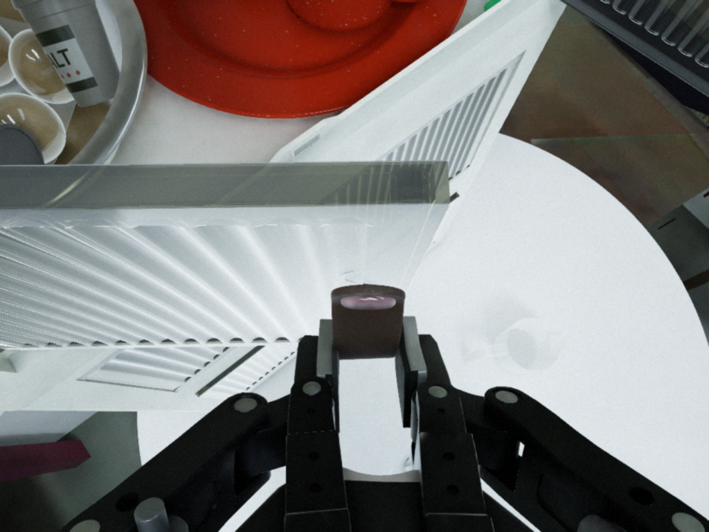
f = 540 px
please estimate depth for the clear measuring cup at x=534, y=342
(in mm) About 861mm.
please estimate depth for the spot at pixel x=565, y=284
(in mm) About 891mm.
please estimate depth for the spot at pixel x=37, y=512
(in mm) About 1471mm.
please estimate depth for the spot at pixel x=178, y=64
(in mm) About 346mm.
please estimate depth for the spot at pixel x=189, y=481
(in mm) About 117mm.
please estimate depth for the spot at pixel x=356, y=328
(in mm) About 161mm.
